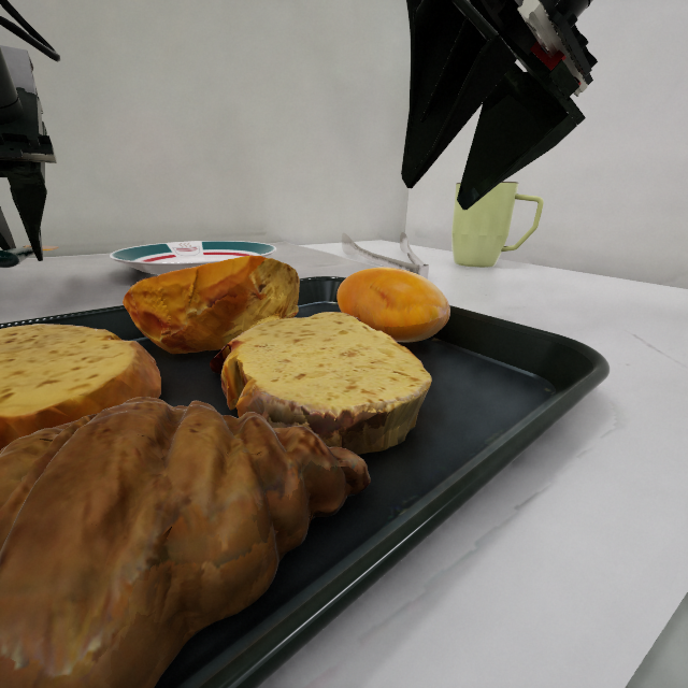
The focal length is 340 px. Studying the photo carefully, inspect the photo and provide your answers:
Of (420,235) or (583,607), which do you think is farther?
(420,235)

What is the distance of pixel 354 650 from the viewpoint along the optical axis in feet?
0.251

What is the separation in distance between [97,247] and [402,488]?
2.187ft

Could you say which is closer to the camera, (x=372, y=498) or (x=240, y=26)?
(x=372, y=498)

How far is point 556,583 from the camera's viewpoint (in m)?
0.090

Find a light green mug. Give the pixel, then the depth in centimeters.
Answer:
[484, 237], 48.1 centimeters

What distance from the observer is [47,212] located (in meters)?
0.527

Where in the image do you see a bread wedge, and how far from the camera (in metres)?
[162,303], 0.190 metres

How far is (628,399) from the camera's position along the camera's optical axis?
174 millimetres

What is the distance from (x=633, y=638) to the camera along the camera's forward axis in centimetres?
7.9

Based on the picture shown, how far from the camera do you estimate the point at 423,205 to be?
0.818 metres

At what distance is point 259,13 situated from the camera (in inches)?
22.60

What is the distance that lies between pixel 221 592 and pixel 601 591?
95 mm

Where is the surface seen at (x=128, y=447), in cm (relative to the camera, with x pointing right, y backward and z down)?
(-5.0, -7.9, 2.4)

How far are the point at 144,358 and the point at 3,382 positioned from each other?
4.9cm

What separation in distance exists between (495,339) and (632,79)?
20.74 inches

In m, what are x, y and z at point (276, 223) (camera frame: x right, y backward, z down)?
(-0.141, -0.711, -0.253)

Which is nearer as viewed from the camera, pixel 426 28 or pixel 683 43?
pixel 426 28

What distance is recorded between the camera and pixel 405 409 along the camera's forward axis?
0.403ft
